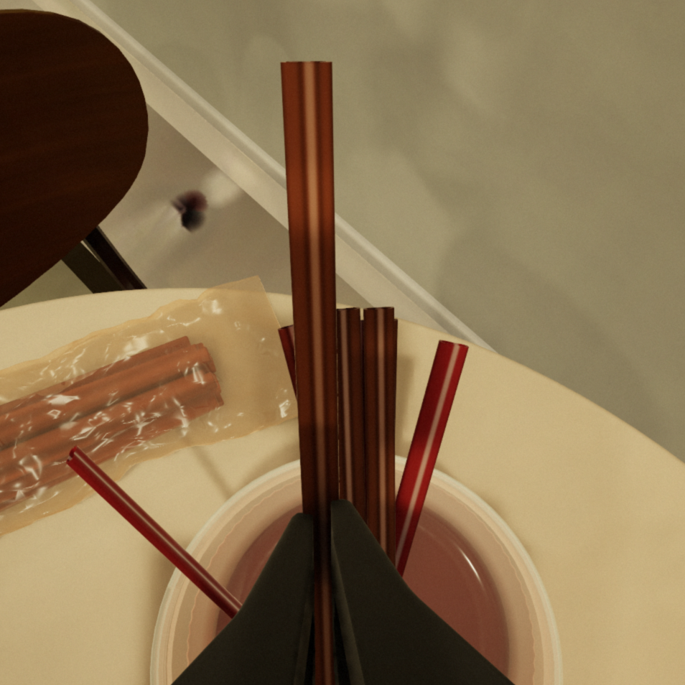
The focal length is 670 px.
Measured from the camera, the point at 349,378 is 13.2 centimetres away.
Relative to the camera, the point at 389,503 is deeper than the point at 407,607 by 6.9 centimetres.
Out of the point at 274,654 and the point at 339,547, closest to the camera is the point at 274,654.
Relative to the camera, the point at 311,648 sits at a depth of 9.9 centimetres.
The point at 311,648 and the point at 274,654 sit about 3.4 centimetres from each other.
